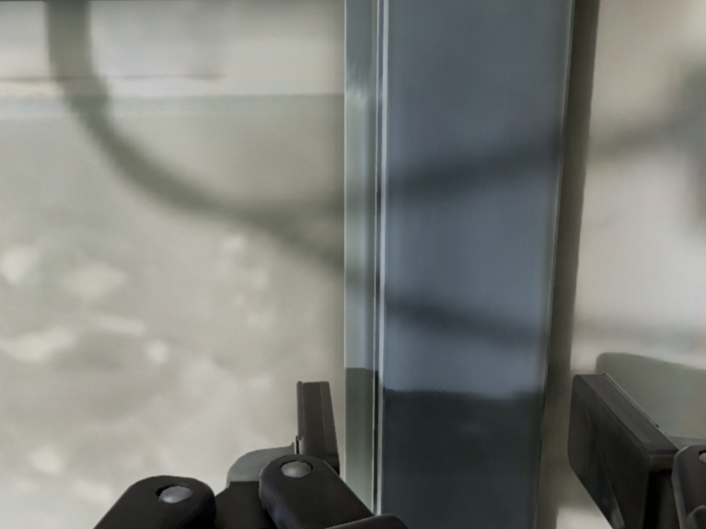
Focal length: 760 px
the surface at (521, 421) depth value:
168 mm
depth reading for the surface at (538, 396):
167 mm
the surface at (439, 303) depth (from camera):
160 mm
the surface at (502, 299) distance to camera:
161 mm
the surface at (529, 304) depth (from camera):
162 mm
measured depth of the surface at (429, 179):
154 mm
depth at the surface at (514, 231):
158 mm
